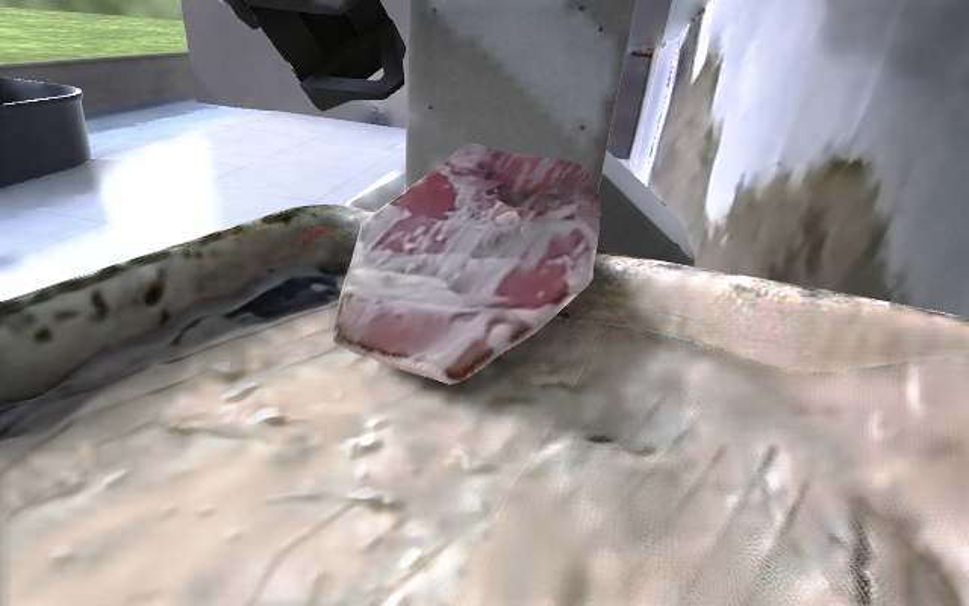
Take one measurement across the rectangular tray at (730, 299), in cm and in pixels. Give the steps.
Real span ≈ 2.9 cm
Opposite edges: (757, 362), (772, 280)
Span in the image = sqrt((772 - 757)^2 + (362 - 280)^2) = 83 px
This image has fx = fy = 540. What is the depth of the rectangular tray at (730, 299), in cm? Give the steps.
Depth = focal length * real span / span in the image = 540 * 2.9 / 83 = 18.9 cm
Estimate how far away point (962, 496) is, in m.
0.154
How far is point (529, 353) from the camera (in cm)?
20.5
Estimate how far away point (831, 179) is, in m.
0.615
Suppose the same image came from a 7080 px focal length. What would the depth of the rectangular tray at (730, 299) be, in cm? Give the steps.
Depth = focal length * real span / span in the image = 7080 * 2.9 / 83 = 247.4 cm
